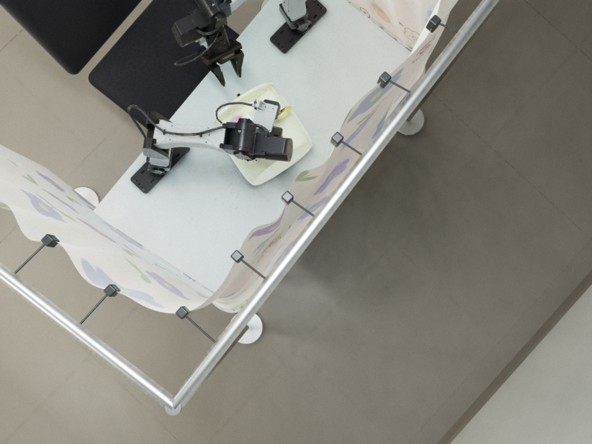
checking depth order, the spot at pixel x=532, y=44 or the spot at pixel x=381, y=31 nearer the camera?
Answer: The spot at pixel x=381, y=31.
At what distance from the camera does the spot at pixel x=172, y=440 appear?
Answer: 2.62 m.
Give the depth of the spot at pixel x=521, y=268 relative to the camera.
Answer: 2.73 m.
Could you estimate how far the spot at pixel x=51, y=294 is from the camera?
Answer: 2.67 m.
